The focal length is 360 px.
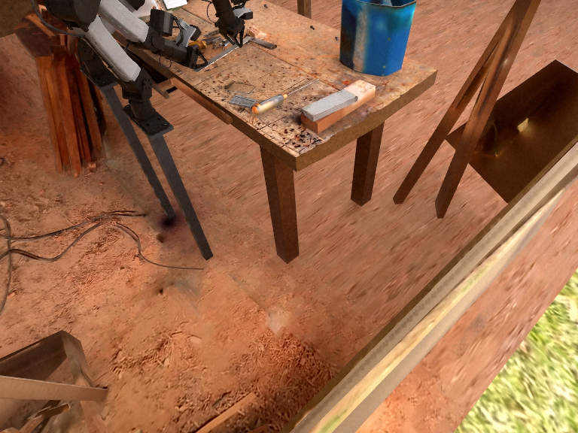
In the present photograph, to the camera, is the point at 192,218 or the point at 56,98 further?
the point at 56,98

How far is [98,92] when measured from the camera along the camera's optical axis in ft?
7.044

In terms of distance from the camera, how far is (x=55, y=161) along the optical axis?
7.239 ft

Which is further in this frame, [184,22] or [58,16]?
[184,22]

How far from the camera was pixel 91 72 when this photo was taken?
1327mm

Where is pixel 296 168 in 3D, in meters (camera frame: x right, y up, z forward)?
(0.021, 0.141, 1.054)

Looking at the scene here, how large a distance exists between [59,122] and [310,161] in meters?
1.787

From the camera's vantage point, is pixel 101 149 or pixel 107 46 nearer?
pixel 107 46

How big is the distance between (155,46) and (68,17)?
0.869 ft

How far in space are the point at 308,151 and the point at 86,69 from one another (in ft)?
3.205

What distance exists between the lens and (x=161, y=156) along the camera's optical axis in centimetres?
125.9

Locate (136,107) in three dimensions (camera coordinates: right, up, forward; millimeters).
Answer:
(-469, 337, 1095)

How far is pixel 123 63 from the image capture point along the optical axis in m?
0.992

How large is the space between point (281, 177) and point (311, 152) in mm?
265

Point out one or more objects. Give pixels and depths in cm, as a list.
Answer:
- grey sharpening stone (331, 106): 106.7 cm
- wooden block (360, 86): 115.9 cm

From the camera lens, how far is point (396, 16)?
1098 mm

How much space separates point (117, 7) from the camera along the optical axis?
36.49 inches

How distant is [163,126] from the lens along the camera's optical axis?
1.108m
